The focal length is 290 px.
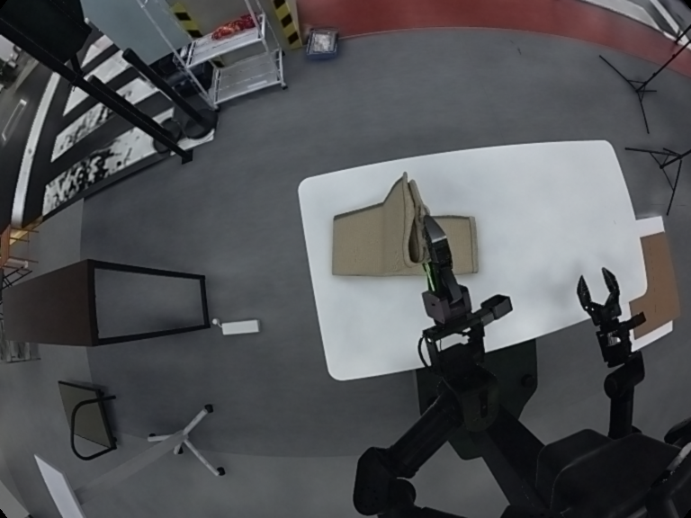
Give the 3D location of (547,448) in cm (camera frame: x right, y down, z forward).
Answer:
(47.2, 44.2, 47.0)

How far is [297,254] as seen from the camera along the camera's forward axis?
165.7 centimetres

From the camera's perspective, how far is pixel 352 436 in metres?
1.496

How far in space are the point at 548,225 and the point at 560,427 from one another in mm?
1534

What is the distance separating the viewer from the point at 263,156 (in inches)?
69.31

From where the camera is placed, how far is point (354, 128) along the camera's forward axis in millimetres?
1705

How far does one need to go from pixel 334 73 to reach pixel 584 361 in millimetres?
2560

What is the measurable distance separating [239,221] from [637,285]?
2029 mm

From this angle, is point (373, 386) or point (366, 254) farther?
point (373, 386)

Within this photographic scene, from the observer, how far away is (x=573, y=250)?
734 millimetres

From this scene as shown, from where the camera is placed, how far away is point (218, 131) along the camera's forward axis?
1838 millimetres

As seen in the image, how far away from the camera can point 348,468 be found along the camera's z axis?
147.1cm

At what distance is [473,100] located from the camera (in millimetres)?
1633

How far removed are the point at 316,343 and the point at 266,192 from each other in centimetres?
94.6

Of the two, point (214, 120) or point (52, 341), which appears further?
point (214, 120)

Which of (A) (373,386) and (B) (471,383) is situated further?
(A) (373,386)

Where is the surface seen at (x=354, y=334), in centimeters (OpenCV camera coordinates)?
(2.6, 20.7, 79.1)
